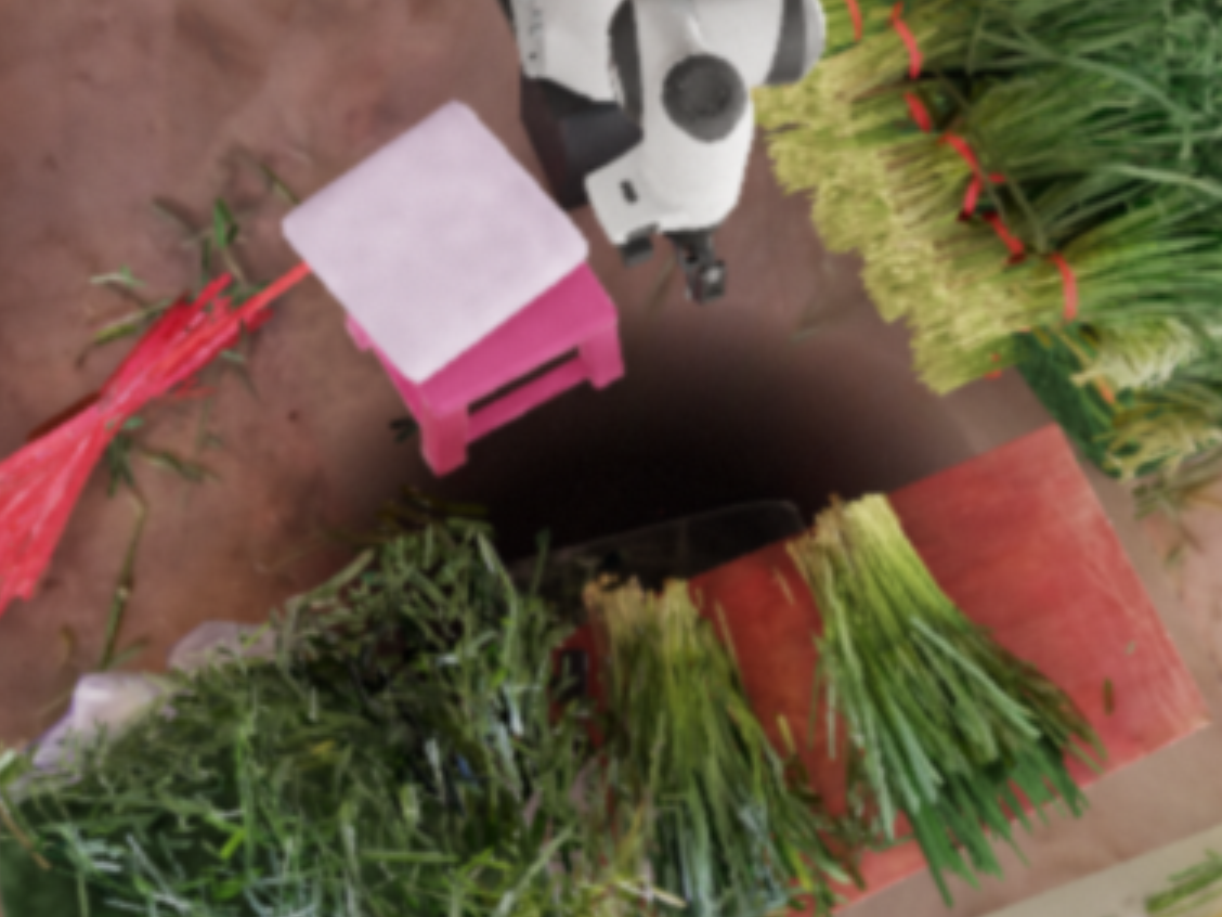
**Width of the pale seat please.
A: 0.8 ft
B: 1.5 ft
C: 0.4 ft**
A

**For this image, determine the depth of the printed plastic mat seen at (1122, 899).
A: 3.5 ft
B: 30.4 ft
C: 14.8 ft
D: 7.2 ft**
D

**Looking at this photo, what's the depth of the pale seat?
A: 6.9 ft
B: 11.9 ft**
A

